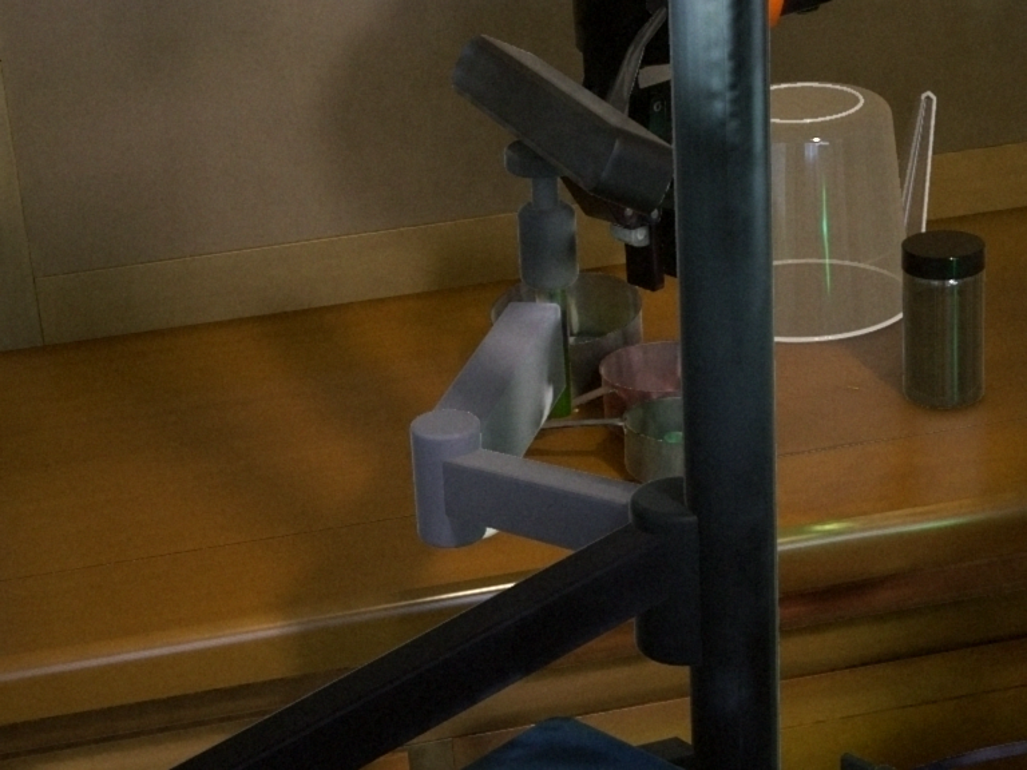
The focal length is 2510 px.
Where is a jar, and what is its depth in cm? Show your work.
Location: (934, 370)
Opposite edges: (902, 339), (983, 338)
Size in pixels = sqrt((983 - 902)^2 + (339 - 338)^2) = 81 px
Actual size: about 4.2 cm
Distance = focal length * actual size / size in pixels = 2510 * 4.2 / 81 = 130.1 cm
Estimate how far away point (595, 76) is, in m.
1.240
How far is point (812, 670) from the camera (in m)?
1.300
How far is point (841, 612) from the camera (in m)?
1.273
